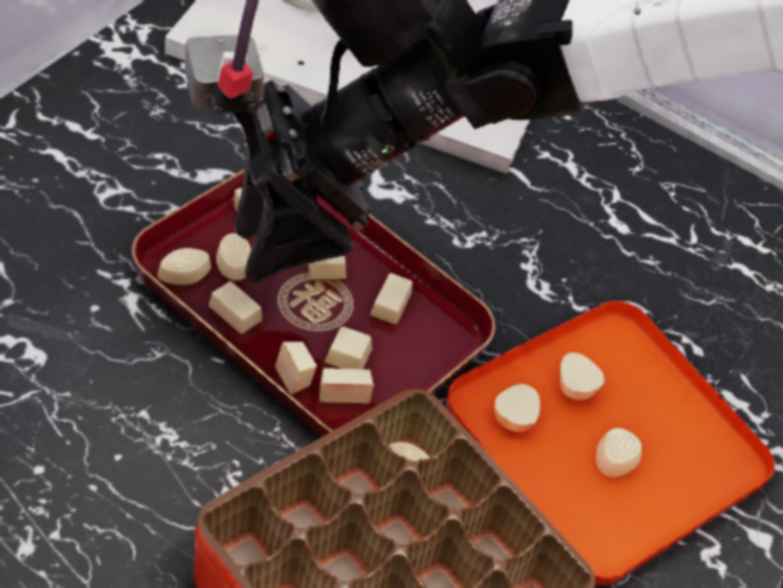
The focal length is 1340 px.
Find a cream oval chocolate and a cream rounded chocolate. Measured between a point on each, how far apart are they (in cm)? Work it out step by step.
Cream oval chocolate: pixel (180, 262), depth: about 96.7 cm
Cream rounded chocolate: pixel (582, 383), depth: about 97.8 cm
Difference in the image plane: about 30.4 cm
Depth difference = 97.8 - 96.7 = 1.1 cm
Straight-line distance = sqrt(difference in the image plane^2 + depth difference^2) = sqrt(30.4^2 + 1.1^2) = 30.4 cm
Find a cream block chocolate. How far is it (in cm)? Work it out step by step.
Location: (389, 305)
Opposite edges: (383, 319), (402, 277)
Size in the image = sqrt((402 - 383)^2 + (319 - 277)^2) = 46 px
Actual size: about 3.6 cm
Depth = focal length * actual size / size in the image = 1340 * 3.6 / 46 = 104.9 cm
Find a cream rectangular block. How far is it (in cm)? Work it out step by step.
Location: (223, 298)
Opposite edges: (215, 290), (255, 324)
Size in the image = sqrt((255 - 215)^2 + (324 - 290)^2) = 52 px
Actual size: about 3.7 cm
Depth = focal length * actual size / size in the image = 1340 * 3.7 / 52 = 95.3 cm
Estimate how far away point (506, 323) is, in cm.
102.3
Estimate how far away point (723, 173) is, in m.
1.191
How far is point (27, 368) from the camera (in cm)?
90.5
